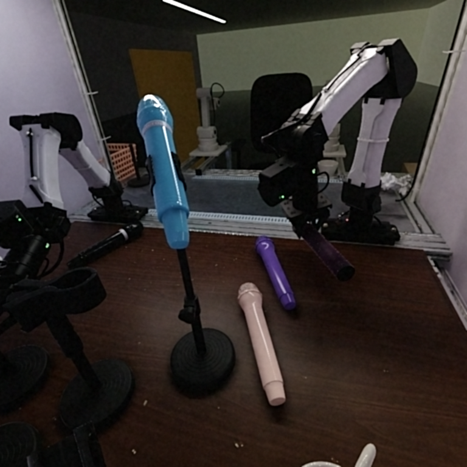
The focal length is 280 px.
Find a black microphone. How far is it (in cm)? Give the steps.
Pixel: (92, 253)
Endpoints: (66, 264), (142, 224)
Size in the image = sqrt((142 - 66)^2 + (264 - 224)^2) = 86 px
Real size ≈ 23.3 cm
Distance from the camera = focal length * real size / size in the image = 280 * 23.3 / 86 = 75.9 cm
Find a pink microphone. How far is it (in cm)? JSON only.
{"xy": [270, 387], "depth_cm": 41.0}
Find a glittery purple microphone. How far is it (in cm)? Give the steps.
Pixel: (320, 243)
Endpoints: (319, 257), (332, 245)
Size in the image = sqrt((332 - 319)^2 + (257 - 245)^2) = 18 px
Real size ≈ 3.7 cm
Distance from the camera = focal length * real size / size in the image = 280 * 3.7 / 18 = 57.6 cm
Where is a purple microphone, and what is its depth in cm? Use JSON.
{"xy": [267, 244], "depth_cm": 70.1}
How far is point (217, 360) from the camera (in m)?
0.462
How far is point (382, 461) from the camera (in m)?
0.349
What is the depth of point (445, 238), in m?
0.743
